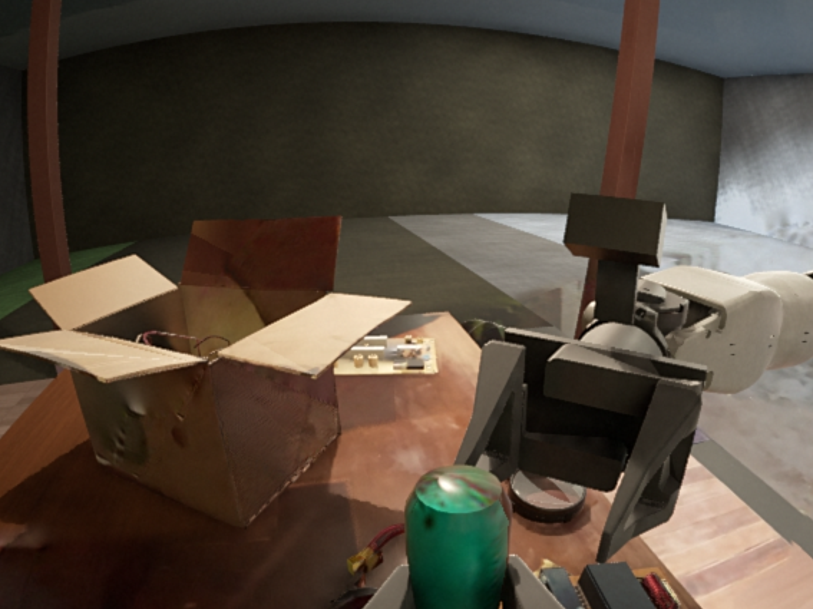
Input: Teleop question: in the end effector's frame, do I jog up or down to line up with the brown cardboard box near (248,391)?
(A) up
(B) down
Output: (B)
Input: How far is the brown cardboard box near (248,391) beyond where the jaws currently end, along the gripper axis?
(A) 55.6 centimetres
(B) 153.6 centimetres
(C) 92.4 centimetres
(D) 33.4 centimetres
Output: (D)
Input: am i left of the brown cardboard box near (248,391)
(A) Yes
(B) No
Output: (B)
